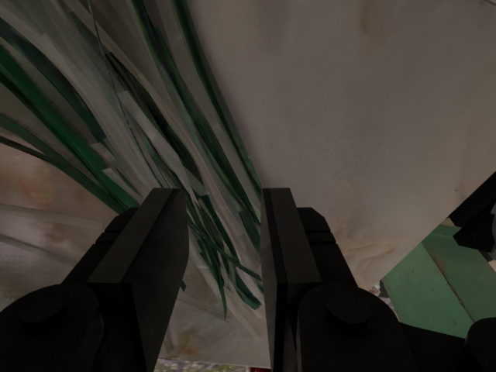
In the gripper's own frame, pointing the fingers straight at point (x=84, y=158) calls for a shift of 13 centimetres left and 5 centimetres down.
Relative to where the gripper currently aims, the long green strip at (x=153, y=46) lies 5 centimetres left and 4 centimetres up.
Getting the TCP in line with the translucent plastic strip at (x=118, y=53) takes 7 centimetres left and 4 centimetres up.
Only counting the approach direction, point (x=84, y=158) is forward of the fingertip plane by 19 centimetres.
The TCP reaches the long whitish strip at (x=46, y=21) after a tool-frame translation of 12 centimetres left, 5 centimetres up and 16 centimetres forward.
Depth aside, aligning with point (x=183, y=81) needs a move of 4 centimetres left and 2 centimetres up.
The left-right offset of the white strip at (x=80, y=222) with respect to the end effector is 16 centimetres left.
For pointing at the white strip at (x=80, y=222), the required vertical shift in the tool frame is down.
